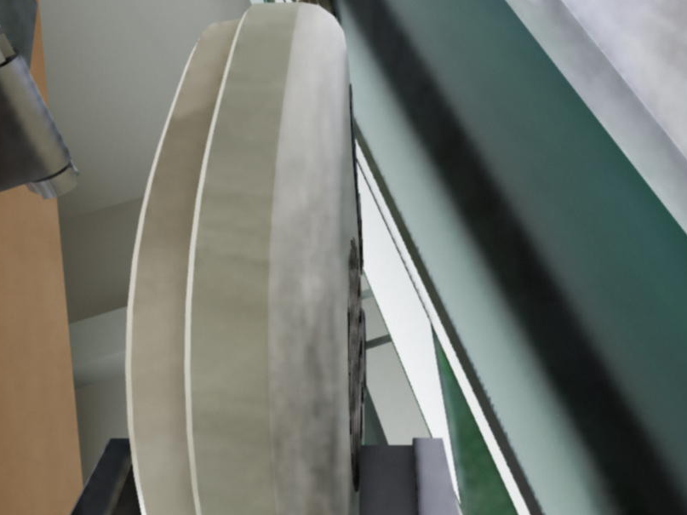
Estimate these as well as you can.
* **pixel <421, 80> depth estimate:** 55.9 cm.
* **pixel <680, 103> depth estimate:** 22.2 cm.
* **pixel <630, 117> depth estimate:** 26.0 cm.
